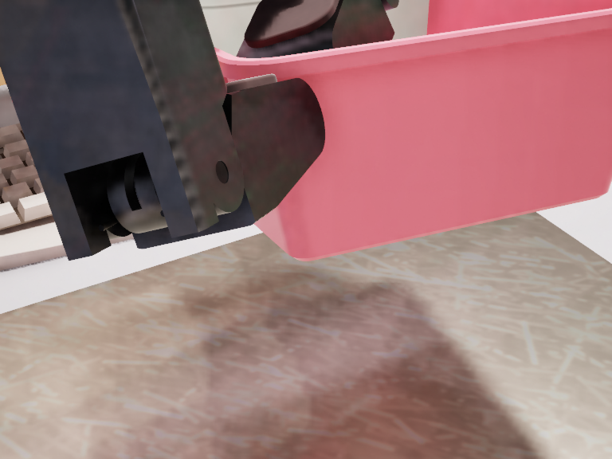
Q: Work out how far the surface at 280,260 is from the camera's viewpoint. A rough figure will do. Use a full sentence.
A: Along the camera's viewing axis, the surface at 280,260 is 0.54 m out.
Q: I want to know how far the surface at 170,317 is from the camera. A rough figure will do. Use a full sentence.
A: The surface at 170,317 lies at roughly 0.50 m from the camera.
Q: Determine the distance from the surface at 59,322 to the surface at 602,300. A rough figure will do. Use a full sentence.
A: Going straight from the surface at 59,322 to the surface at 602,300 covers 0.27 m.
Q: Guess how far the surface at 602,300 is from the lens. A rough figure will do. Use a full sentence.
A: From where the picture was taken, the surface at 602,300 is about 0.49 m away.
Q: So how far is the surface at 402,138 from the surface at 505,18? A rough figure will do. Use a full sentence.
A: The distance of the surface at 402,138 from the surface at 505,18 is about 0.13 m.
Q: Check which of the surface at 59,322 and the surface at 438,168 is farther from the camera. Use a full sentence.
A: As for the surface at 59,322 and the surface at 438,168, the farther away is the surface at 59,322.
